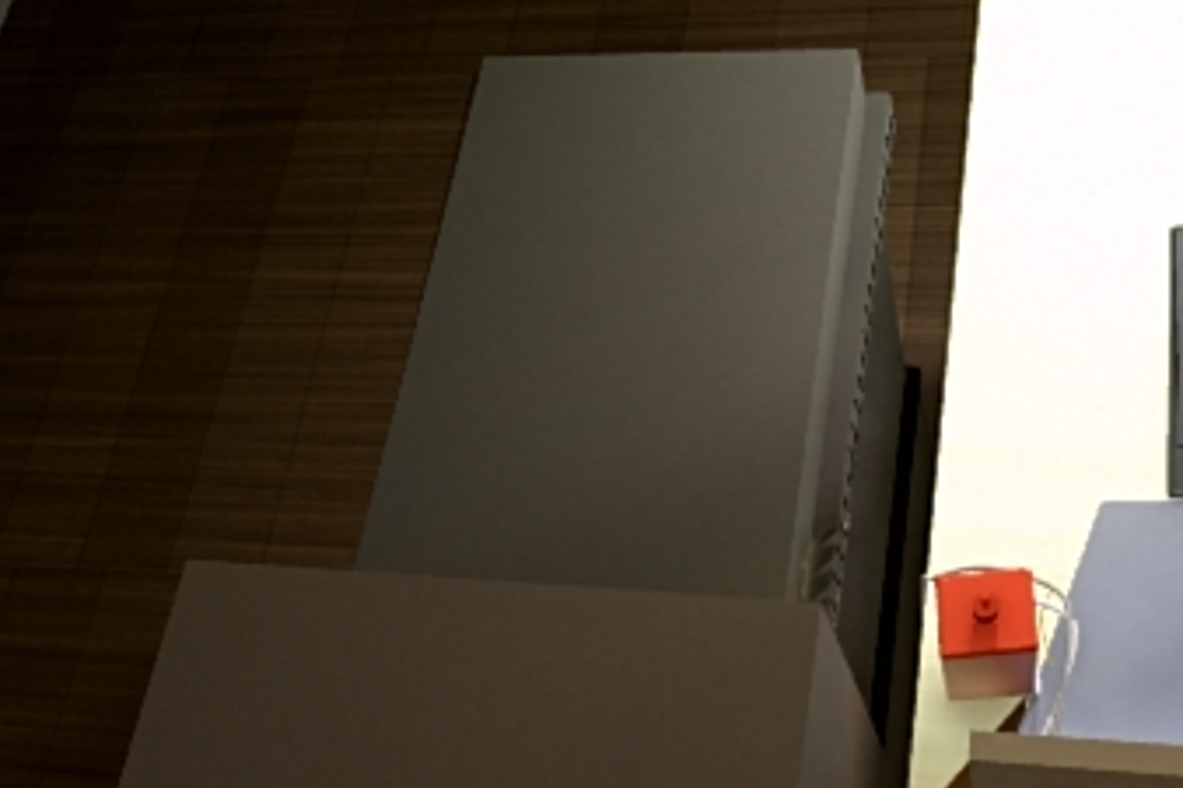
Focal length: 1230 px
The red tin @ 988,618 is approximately 69 millimeters in width.
